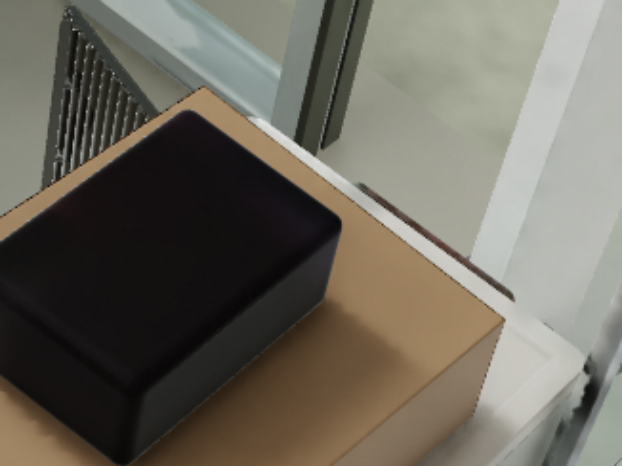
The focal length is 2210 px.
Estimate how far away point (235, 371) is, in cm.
124.7
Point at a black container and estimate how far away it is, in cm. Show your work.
Pixel: (113, 358)
Edge pixels: (19, 390), (277, 171)
Apparent span = sqrt((277 - 19)^2 + (390 - 171)^2) = 338 px
Actual span ≈ 19.1 cm
Distance = focal length * actual span / apparent span = 2210 * 19.1 / 338 = 124.9 cm
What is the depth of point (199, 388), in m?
1.215
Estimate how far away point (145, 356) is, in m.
1.156
